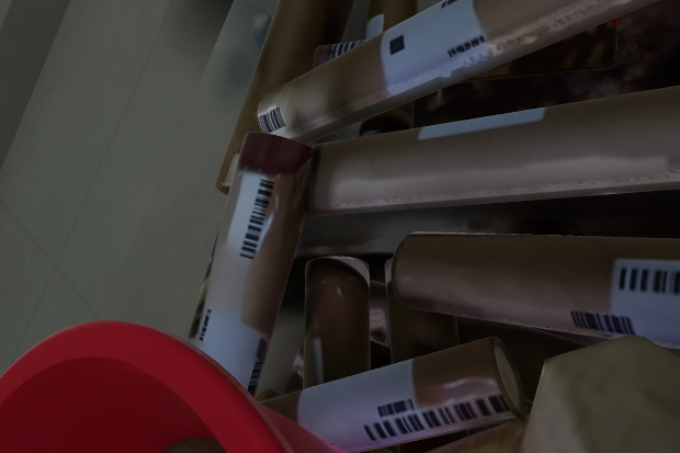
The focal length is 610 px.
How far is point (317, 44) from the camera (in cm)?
59.5
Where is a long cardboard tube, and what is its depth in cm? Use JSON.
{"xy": [611, 289], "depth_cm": 29.9}
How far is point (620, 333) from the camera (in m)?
0.30
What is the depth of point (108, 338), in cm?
29.6
